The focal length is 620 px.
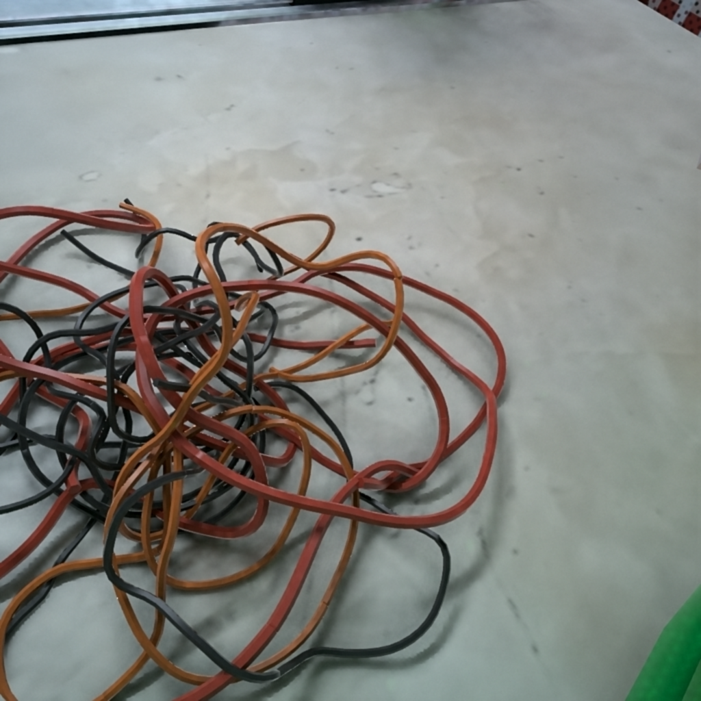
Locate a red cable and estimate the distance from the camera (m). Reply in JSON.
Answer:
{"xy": [288, 598], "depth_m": 0.138}

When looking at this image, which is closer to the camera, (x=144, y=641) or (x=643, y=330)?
(x=144, y=641)

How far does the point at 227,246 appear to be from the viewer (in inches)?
9.43

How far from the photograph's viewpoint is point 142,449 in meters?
0.144

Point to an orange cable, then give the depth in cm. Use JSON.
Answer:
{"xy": [121, 482], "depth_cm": 14.5}

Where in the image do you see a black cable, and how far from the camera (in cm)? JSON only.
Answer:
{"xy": [272, 674], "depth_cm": 13.3}

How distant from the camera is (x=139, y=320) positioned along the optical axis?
0.142 meters

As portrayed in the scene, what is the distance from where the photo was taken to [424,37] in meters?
0.404

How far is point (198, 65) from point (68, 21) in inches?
3.04

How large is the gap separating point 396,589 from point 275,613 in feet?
0.145

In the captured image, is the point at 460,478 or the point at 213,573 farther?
the point at 460,478

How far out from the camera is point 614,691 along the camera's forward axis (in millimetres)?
163

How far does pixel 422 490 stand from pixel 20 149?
207 mm

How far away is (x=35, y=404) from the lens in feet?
0.590

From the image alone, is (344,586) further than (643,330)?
No

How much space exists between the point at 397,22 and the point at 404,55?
0.047m

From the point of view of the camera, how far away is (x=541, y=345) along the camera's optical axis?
24.2 centimetres

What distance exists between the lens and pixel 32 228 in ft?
0.733

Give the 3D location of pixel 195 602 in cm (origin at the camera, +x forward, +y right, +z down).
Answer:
(15.5, -3.9, 6.3)

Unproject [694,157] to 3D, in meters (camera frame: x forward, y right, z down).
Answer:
(0.377, 0.209, -0.117)
